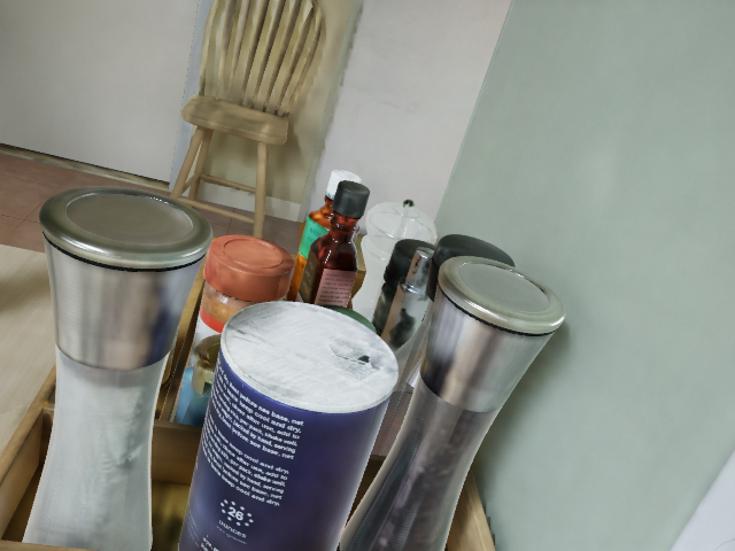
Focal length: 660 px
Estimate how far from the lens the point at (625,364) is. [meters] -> 0.294 meters
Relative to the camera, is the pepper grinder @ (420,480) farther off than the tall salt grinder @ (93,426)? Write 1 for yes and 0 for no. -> 1
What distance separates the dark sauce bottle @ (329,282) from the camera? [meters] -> 0.531 meters
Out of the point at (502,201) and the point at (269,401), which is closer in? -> the point at (269,401)
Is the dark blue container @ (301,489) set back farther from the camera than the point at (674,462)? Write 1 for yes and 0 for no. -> 1
